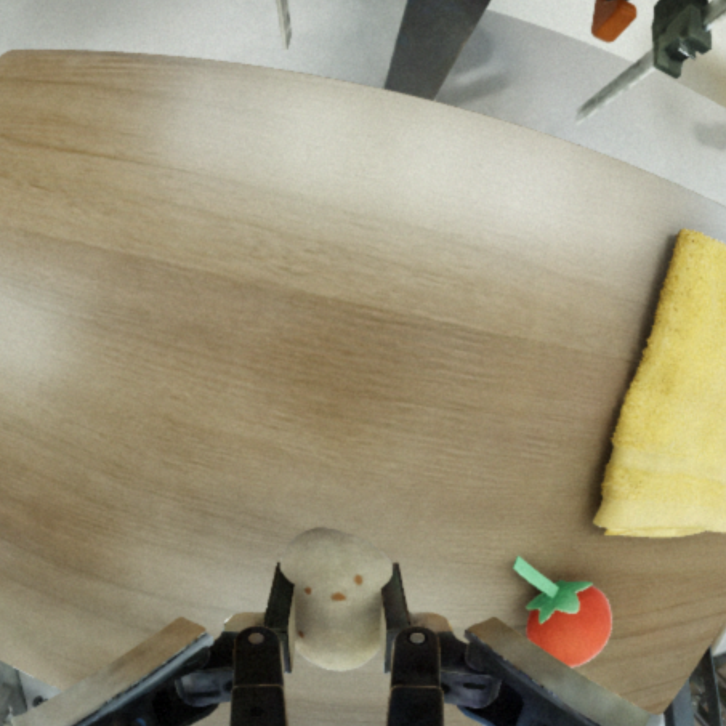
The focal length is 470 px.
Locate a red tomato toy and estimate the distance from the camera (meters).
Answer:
(576,630), 0.211 meters

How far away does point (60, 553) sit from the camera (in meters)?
0.229

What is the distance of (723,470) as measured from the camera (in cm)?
22.9

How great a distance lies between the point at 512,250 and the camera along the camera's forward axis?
21.6cm

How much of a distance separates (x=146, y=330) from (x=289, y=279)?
75 millimetres

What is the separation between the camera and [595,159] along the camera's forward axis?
211mm

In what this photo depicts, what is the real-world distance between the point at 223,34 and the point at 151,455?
3.169 feet

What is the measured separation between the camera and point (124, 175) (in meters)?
0.195

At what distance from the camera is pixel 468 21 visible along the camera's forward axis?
0.357m

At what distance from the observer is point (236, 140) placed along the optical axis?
0.197 m

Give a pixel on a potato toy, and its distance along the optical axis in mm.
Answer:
(329, 606), 134 mm

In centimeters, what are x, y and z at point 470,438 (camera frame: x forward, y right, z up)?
(23.1, 5.4, -3.9)

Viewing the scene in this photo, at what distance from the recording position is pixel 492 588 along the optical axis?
9.88 inches

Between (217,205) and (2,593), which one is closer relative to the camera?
(217,205)

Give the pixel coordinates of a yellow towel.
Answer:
(681,447)

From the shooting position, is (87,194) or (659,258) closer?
(87,194)

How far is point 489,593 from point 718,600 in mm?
237

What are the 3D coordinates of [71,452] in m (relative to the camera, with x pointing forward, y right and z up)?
(0.218, -0.157, -0.055)

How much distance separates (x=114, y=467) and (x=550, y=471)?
23.3 cm

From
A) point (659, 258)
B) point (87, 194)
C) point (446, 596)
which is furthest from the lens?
point (446, 596)
